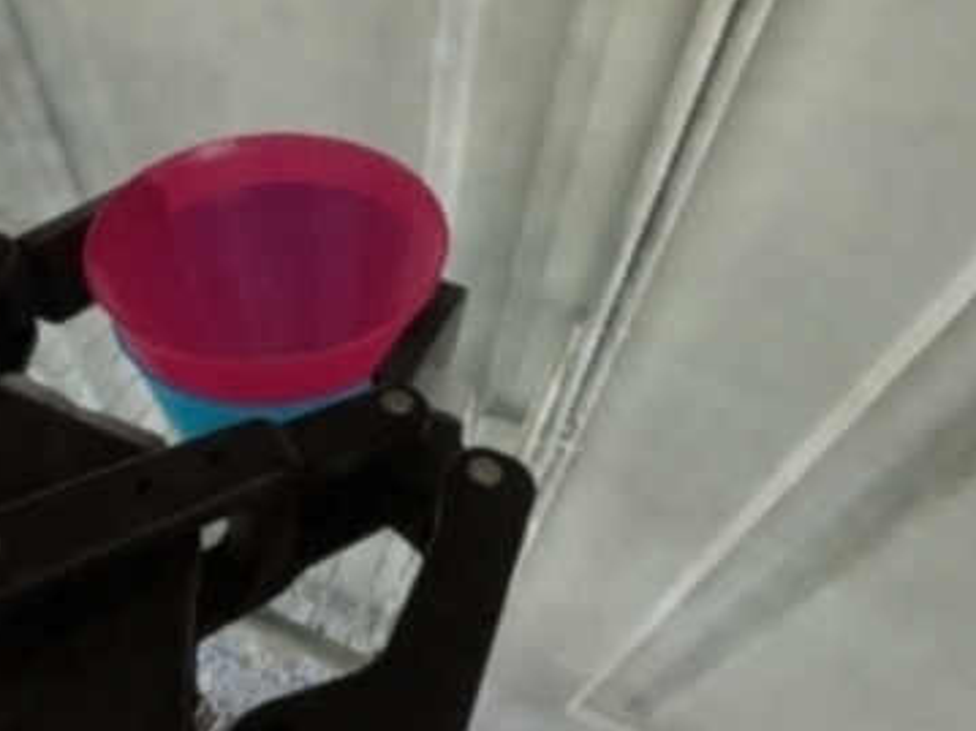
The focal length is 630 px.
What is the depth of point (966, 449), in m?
0.198
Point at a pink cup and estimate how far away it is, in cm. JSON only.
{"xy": [267, 294], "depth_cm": 19.6}
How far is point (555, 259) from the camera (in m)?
0.199
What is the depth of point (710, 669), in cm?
35.0
